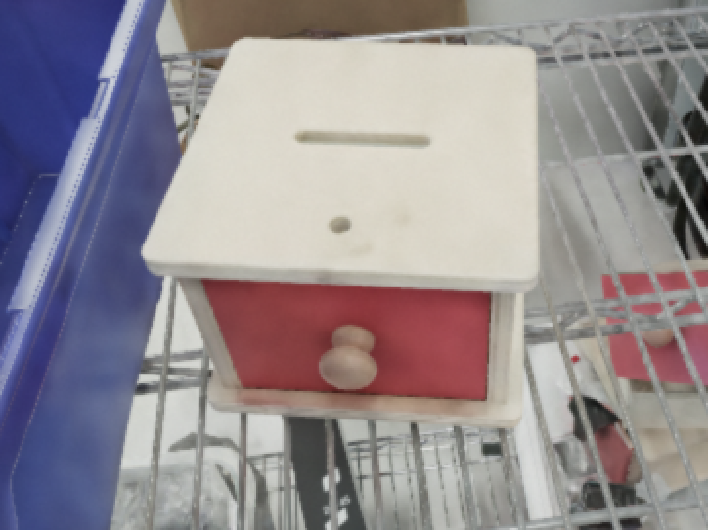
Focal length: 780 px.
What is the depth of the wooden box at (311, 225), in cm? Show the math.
Real size ~ 15.0 cm
Opposite edges: (156, 216), (539, 239)
Size in the image = sqrt((539 - 156)**2 + (239 - 216)**2) = 384 px
Depth = focal length * real size / size in the image = 780 * 15.0 / 384 = 30.5 cm
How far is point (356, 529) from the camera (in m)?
0.810
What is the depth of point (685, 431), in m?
0.729
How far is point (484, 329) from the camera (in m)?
0.325
